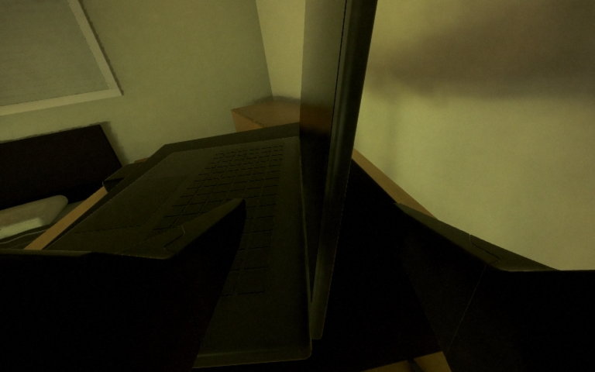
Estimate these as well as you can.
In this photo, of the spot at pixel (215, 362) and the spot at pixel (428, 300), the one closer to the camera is the spot at pixel (428, 300).
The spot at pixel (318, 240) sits 89 millimetres from the camera.
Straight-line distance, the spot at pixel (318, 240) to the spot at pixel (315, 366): 134 millimetres.
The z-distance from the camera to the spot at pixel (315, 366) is 167 millimetres.
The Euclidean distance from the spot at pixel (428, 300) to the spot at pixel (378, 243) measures 101 millimetres.
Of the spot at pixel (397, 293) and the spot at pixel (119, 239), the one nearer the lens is the spot at pixel (397, 293).
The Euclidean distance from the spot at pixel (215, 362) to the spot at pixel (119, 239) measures 149 millimetres.
